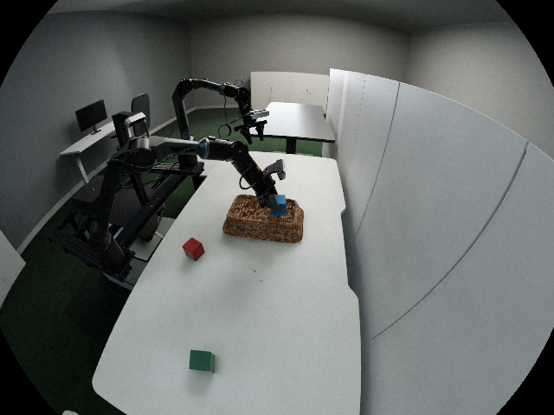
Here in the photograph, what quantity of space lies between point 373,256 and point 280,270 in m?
0.29

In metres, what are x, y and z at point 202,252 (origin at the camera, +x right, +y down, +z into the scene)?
(-0.250, 0.152, 0.653)

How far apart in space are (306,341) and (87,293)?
71.60 inches

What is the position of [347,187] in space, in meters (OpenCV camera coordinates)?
(0.360, -0.104, 1.015)

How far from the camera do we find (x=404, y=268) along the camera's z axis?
1.218ft

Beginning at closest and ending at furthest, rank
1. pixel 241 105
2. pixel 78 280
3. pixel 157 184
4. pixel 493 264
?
1. pixel 493 264
2. pixel 241 105
3. pixel 157 184
4. pixel 78 280

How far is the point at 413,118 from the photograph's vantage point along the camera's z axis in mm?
365

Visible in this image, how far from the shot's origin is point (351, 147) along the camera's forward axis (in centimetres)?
97.5

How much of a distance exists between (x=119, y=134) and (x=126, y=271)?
47.9 centimetres

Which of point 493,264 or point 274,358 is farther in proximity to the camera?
point 274,358

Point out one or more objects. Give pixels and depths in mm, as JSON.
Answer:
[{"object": "red cube", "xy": [197, 250], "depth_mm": 628}, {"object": "basket", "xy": [248, 202], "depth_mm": 788}, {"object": "green cube", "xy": [205, 366], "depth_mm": 349}]

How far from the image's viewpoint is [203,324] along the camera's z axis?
47.3cm

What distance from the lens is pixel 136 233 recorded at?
2.218 ft

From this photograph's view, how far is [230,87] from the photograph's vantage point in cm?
78.2

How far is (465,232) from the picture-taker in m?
0.21

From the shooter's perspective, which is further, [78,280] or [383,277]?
[78,280]

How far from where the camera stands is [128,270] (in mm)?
537

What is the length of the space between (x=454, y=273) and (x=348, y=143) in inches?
37.76
